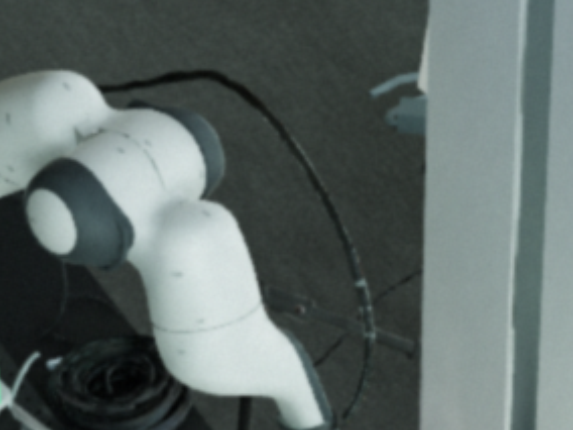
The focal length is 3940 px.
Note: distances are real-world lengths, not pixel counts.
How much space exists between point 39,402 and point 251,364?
0.624m

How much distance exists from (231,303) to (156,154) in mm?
166

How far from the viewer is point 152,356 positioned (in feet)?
14.665

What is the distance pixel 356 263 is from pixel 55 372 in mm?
616

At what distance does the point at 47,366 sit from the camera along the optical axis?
177.60 inches

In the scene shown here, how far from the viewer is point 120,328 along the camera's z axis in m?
4.573

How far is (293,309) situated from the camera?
4.249m

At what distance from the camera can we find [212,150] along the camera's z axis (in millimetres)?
3914

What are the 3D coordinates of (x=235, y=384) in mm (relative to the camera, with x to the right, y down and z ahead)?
(-50, 166, 3872)

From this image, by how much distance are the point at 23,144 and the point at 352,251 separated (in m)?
0.346

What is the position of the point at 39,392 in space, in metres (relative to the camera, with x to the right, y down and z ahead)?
(-0.280, 0.201, 4.477)

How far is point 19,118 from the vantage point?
12.815 feet

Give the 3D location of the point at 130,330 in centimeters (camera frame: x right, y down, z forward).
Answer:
(-18.1, 13.3, 457.0)

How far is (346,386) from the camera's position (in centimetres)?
581.2

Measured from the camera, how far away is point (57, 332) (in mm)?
4568

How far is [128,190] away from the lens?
383.7 cm
